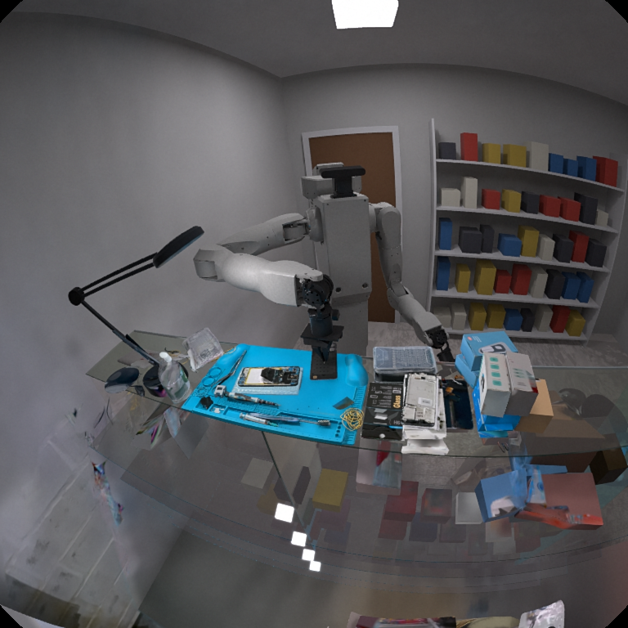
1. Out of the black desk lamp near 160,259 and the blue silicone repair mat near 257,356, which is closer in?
the black desk lamp
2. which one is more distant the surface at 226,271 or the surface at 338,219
the surface at 338,219
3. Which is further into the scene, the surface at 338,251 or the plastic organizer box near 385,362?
the surface at 338,251
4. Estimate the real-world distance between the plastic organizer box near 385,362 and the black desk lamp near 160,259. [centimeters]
58.2 centimeters
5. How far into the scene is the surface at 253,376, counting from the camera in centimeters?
80.3 centimeters
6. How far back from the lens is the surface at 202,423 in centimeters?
93.1 centimeters
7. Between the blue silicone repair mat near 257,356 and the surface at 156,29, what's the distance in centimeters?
169.1 centimeters
